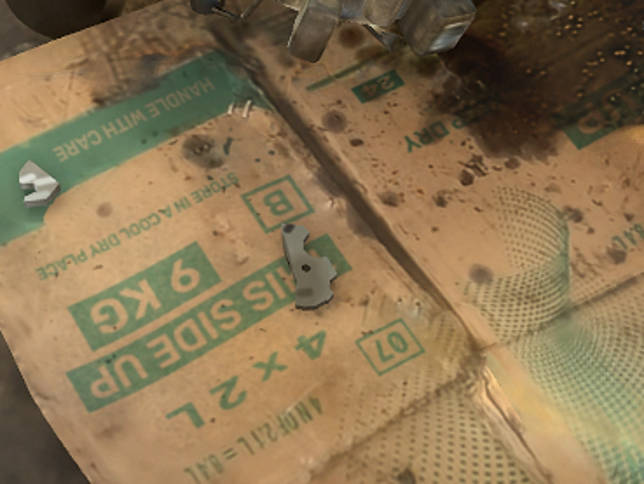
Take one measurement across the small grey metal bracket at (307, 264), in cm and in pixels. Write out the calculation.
Actual size ~ 2.7 cm
Opposite edges: (290, 268), (329, 260)
Size in the image = sqrt((329 - 290)**2 + (268 - 260)**2) = 40 px
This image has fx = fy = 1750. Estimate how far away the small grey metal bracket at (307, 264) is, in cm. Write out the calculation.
Depth = focal length * actual size / size in the image = 1750 * 2.7 / 40 = 118.1 cm
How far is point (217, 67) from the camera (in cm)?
122.8
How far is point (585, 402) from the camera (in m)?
1.097
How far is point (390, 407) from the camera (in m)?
1.085
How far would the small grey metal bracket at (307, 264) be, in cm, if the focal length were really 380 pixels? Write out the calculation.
Depth = focal length * actual size / size in the image = 380 * 2.7 / 40 = 25.6 cm
